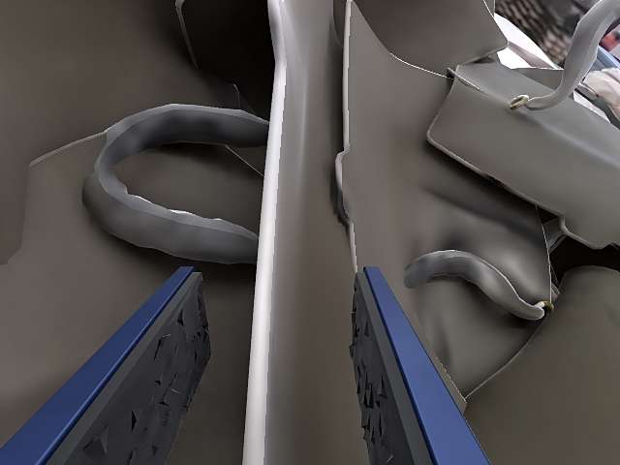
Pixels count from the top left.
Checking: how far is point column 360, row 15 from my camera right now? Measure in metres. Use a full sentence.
From where the picture was taken, point column 360, row 15 is about 0.24 m away.

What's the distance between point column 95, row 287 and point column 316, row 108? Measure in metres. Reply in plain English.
Straight-line distance, point column 95, row 287 to point column 316, row 108: 0.15 m.

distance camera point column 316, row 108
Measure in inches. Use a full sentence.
From the lens, point column 316, row 108 is about 8 in away.

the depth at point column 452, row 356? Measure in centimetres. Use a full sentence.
Point column 452, row 356 is at a depth of 21 cm.

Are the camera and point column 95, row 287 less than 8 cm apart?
No.

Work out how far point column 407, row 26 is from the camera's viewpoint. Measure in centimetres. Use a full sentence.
Point column 407, row 26 has a depth from the camera of 31 cm.

